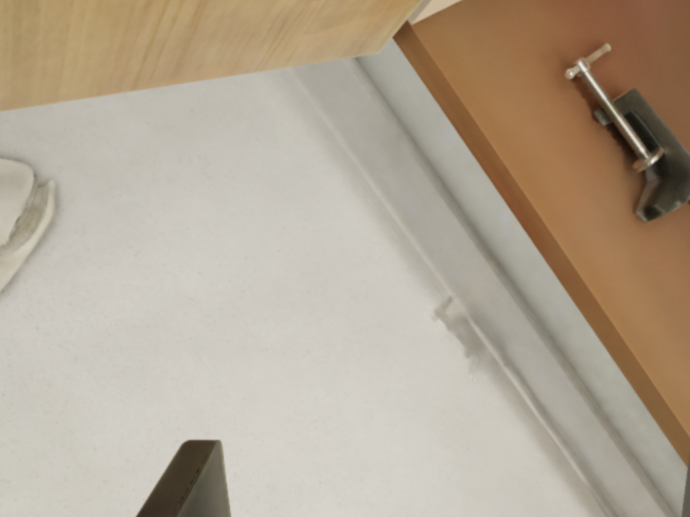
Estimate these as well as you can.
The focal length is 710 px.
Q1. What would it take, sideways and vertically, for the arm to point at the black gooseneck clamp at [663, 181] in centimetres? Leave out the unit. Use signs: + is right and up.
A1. (+15.3, +0.2)

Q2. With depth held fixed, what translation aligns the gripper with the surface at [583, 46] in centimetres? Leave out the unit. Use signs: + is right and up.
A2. (+10.3, +8.7)

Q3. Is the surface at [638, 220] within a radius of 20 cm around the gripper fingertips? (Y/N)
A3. N

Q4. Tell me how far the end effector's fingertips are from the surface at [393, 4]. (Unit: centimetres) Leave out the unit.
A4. 30.3

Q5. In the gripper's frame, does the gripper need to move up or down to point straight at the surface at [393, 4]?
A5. up

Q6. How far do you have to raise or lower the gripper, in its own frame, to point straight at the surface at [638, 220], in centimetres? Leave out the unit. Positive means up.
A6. -2.4

